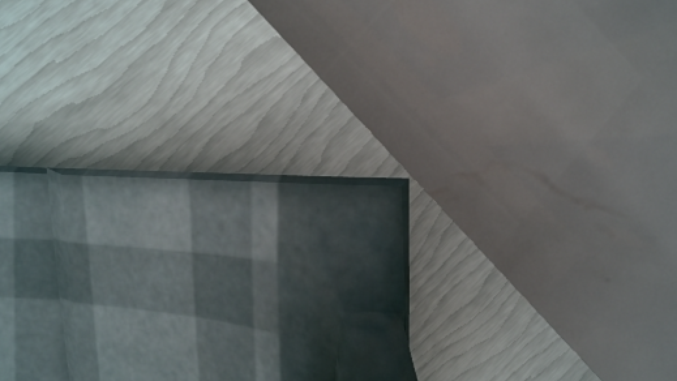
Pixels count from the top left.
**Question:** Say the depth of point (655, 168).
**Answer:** 28.2cm

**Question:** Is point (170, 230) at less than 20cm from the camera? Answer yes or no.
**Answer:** Yes

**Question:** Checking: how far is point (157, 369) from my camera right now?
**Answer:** 12.0cm

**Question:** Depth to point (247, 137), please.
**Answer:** 15.2cm

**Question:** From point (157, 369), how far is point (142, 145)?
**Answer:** 6.0cm

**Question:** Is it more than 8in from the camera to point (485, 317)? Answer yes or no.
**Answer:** No

